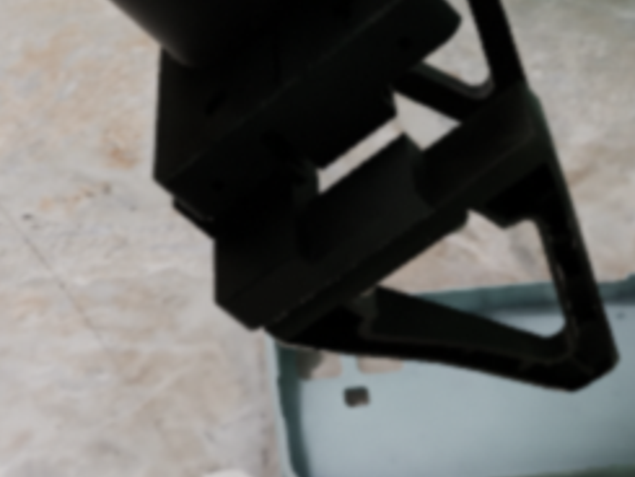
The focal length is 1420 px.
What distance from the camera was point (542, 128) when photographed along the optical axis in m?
0.244

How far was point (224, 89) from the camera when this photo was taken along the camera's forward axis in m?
0.267

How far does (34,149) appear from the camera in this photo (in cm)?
50.3

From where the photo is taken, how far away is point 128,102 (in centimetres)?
52.4

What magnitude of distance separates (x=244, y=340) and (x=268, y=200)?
161 millimetres

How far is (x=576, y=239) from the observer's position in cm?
26.3

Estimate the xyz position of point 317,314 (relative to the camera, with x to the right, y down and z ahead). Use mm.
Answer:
(0, 14, 260)

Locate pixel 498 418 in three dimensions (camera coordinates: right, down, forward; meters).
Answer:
(0.050, 0.050, 0.393)

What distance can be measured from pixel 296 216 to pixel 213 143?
20 millimetres

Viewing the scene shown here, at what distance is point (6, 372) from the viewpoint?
417mm

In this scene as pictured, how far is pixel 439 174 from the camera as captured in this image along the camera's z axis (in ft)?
0.828

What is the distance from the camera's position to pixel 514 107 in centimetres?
24.8

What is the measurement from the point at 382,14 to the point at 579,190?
0.249m

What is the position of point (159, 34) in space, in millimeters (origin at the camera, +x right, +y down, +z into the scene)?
(-31, -40, 277)

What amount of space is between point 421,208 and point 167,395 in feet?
0.589

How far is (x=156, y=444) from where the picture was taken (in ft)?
1.289
